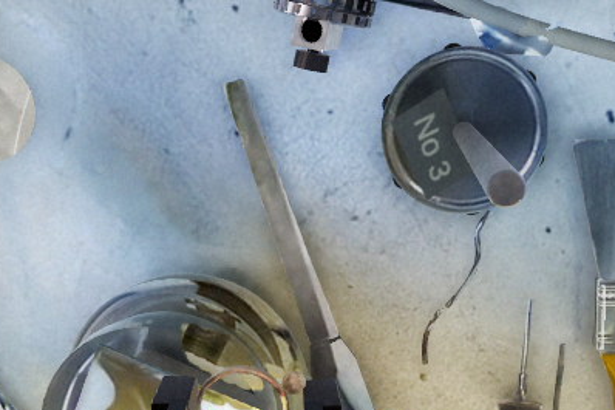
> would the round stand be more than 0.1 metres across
no
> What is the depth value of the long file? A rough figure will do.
approximately 0.41 metres
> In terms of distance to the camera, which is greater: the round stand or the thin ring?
the round stand
